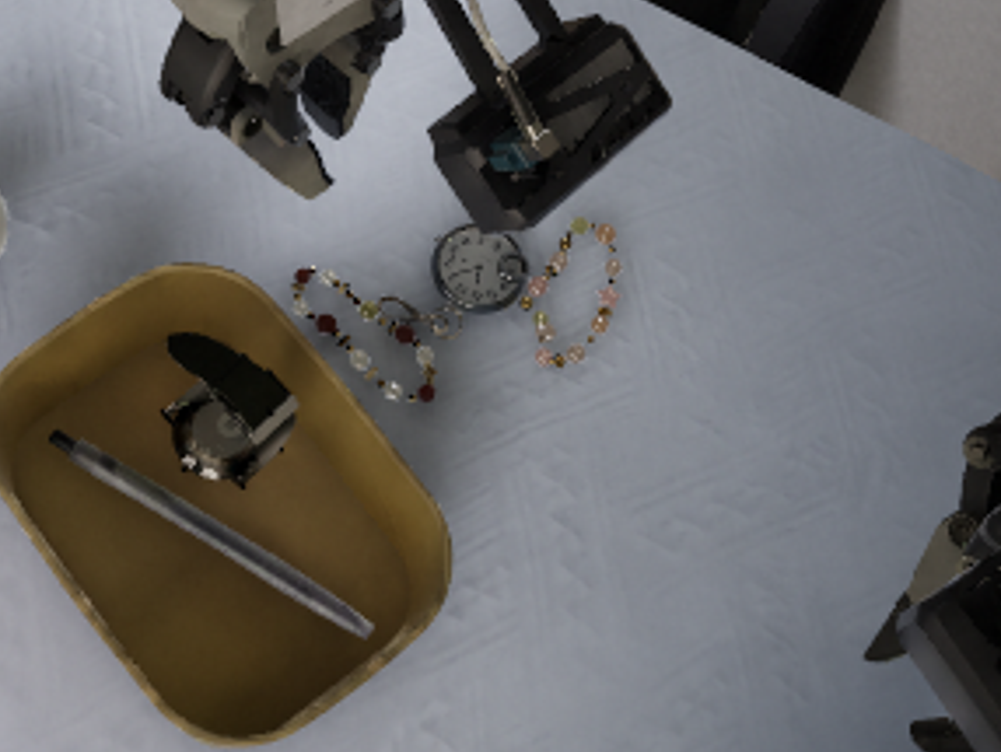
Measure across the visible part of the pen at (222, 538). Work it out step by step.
Actual size ≈ 14.2 cm
Edge pixels: (51, 433), (370, 630)
Size in the image = √((370 − 51)² + (630 − 433)²) = 375 px
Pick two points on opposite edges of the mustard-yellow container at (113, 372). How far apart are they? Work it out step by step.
Actual size ≈ 17.2 cm
Edge pixels: (72, 315), (359, 688)
Size in the image = √((359 − 72)² + (688 − 315)²) = 471 px
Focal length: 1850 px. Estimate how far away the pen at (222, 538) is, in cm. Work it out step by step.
Distance from the camera = focal length × actual size ÷ size in the image = 1850 × 14.2 ÷ 375 = 70.1 cm
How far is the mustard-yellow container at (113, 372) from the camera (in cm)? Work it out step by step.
Distance from the camera = focal length × actual size ÷ size in the image = 1850 × 17.2 ÷ 471 = 67.6 cm
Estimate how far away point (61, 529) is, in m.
0.695
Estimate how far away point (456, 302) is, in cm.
76.2
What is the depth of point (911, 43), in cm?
133.5
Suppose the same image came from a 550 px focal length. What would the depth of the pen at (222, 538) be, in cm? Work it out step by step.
Distance from the camera = focal length × actual size ÷ size in the image = 550 × 14.2 ÷ 375 = 20.8 cm
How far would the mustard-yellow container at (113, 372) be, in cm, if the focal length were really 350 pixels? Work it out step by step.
Distance from the camera = focal length × actual size ÷ size in the image = 350 × 17.2 ÷ 471 = 12.8 cm
